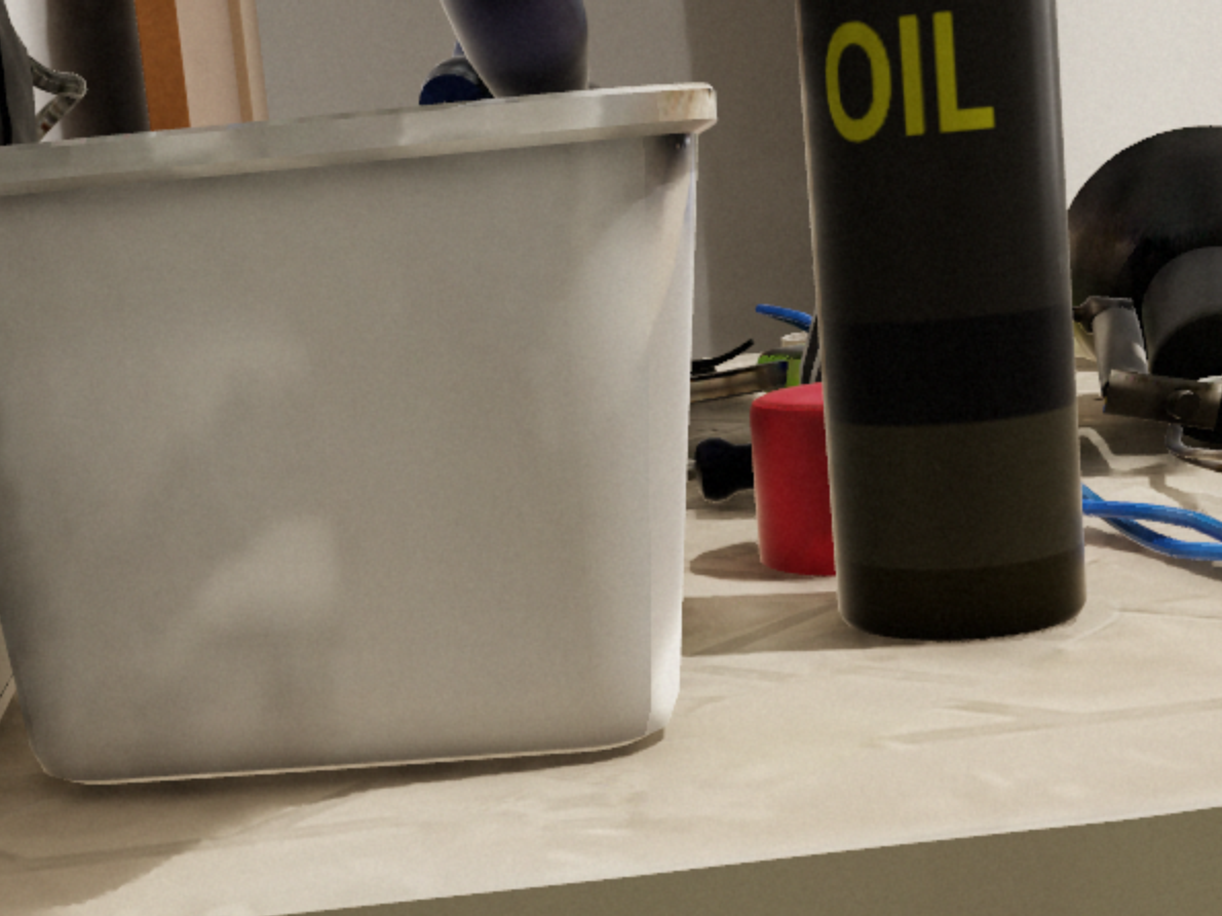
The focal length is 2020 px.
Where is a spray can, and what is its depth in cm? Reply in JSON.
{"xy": [988, 518], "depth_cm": 40.9}
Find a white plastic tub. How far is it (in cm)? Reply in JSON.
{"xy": [485, 368], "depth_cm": 33.8}
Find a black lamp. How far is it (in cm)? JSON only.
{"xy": [1169, 257], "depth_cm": 65.9}
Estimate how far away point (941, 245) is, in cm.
40.0
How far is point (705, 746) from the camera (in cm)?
35.9
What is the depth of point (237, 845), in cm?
32.9
